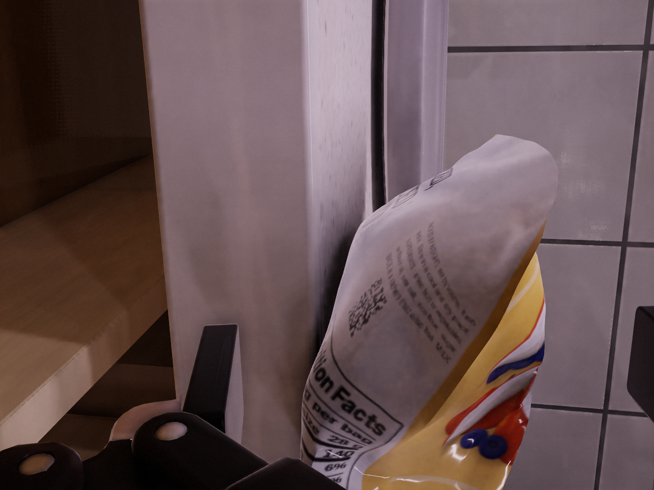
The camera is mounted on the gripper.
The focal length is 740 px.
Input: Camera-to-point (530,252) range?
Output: roughly 12.2 cm
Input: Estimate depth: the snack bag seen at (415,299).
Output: roughly 14.8 cm
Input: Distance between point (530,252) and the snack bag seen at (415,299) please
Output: roughly 3.2 cm
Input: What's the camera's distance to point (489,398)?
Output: roughly 15.9 cm
